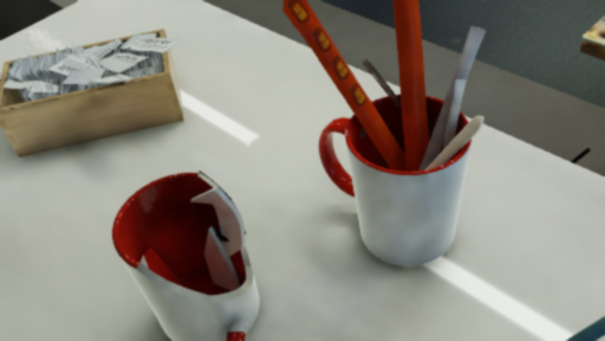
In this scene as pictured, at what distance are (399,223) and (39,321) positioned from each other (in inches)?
11.73

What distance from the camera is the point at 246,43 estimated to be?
778mm

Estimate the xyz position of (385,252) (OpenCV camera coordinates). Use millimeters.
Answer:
(66, 65, 506)

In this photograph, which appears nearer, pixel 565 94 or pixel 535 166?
pixel 535 166

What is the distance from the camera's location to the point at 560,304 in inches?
18.62

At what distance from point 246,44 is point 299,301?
382 millimetres

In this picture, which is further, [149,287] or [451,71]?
[451,71]

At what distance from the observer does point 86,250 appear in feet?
1.85

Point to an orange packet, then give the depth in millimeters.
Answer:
(412, 110), 481 millimeters

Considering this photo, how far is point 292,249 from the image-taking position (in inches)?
21.20

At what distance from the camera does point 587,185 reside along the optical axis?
0.55m

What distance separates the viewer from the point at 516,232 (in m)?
0.53

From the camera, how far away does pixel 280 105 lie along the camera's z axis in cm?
68.2

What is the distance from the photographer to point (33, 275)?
54.9cm

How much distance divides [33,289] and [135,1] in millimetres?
482

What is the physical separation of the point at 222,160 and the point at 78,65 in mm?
181

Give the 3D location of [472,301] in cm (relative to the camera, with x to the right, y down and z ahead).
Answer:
(12.8, 9.9, 48.3)

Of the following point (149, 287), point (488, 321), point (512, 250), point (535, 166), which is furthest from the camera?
point (535, 166)
